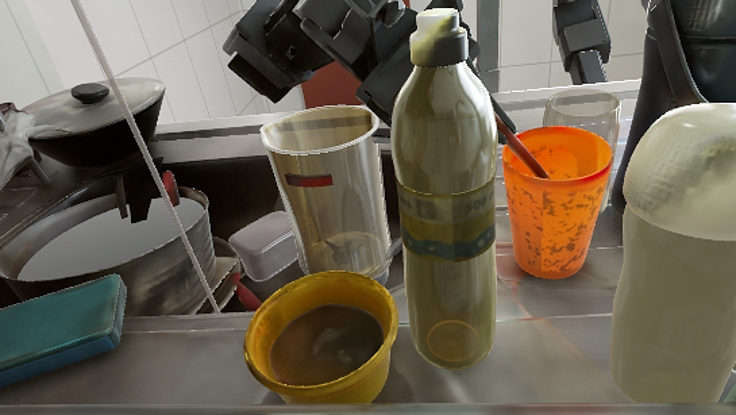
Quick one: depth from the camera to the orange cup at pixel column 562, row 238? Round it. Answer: 36 centimetres
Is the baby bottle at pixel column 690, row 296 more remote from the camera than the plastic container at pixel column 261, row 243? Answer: no
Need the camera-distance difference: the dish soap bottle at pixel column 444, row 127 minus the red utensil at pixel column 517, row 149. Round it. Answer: -11 centimetres
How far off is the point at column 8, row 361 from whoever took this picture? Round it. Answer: 35 centimetres
